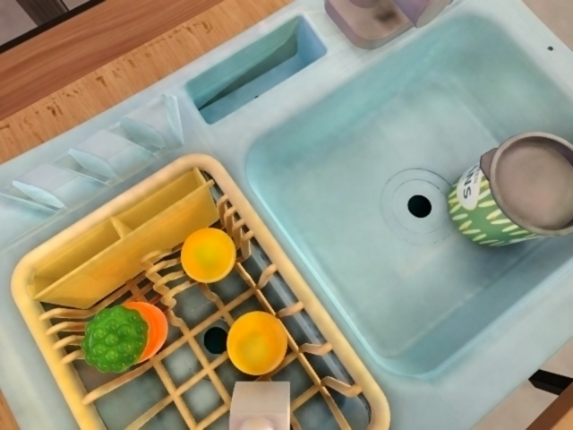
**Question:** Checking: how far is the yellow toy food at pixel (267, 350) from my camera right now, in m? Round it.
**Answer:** 0.20 m

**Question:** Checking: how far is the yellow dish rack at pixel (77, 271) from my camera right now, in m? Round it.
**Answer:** 0.19 m

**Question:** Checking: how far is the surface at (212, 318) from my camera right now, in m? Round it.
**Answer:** 0.24 m

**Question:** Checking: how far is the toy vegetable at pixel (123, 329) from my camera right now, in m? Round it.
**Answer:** 0.18 m

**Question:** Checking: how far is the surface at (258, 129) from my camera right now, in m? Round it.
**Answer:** 0.22 m

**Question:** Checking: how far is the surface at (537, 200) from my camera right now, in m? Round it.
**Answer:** 0.22 m

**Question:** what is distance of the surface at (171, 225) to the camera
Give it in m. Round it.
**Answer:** 0.21 m

